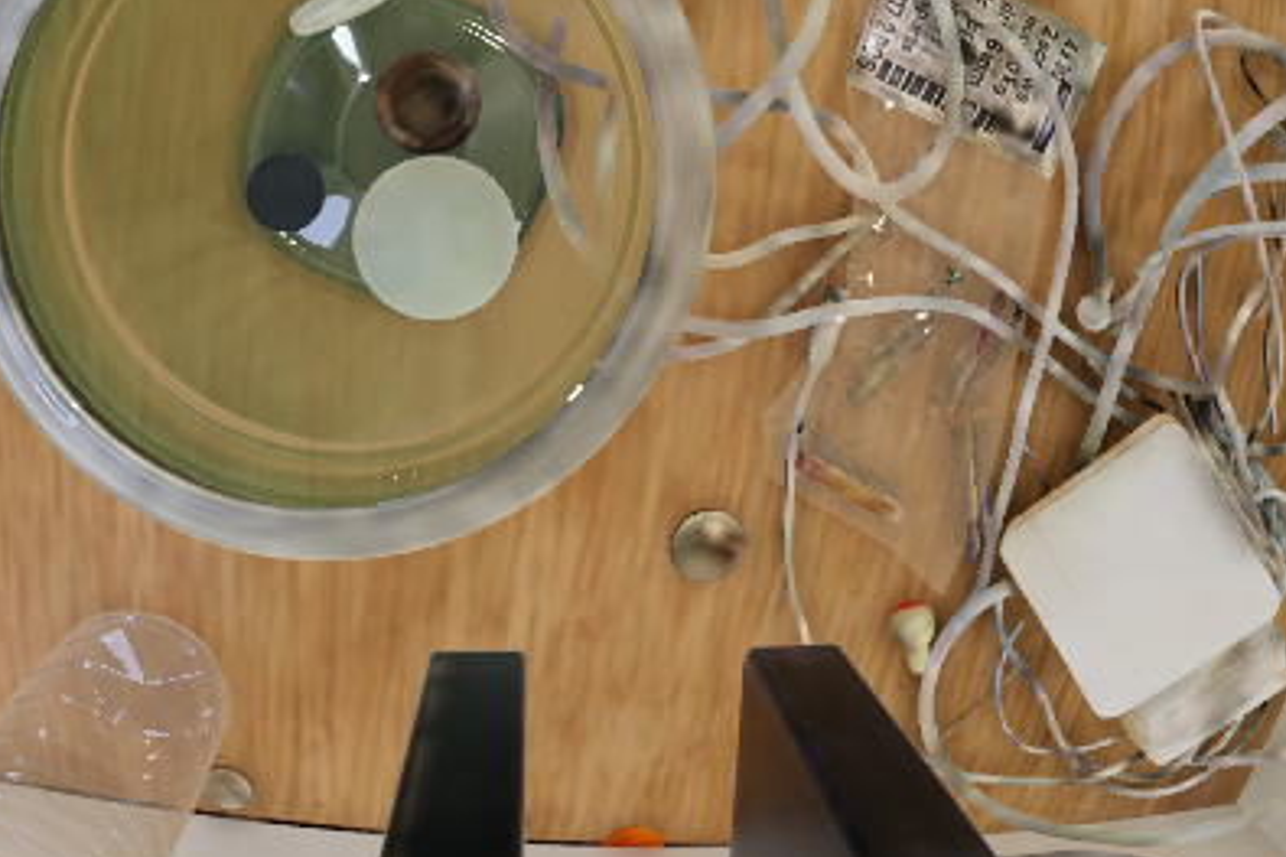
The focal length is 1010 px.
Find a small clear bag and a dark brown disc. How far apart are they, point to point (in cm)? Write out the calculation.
Small clear bag: pixel (864, 379), depth: about 27.8 cm
Dark brown disc: pixel (444, 109), depth: about 24.6 cm
Difference in the image plane: about 13.6 cm
Depth difference = 27.8 - 24.6 = 3.2 cm
Total distance = sqrt(difference in the image plane^2 + depth difference^2) = sqrt(13.6^2 + 3.2^2) = 14.0 cm
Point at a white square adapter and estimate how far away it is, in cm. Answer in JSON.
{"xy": [1157, 526], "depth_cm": 26.0}
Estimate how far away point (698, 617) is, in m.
0.307
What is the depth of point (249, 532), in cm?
11.1
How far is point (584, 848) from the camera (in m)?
0.327
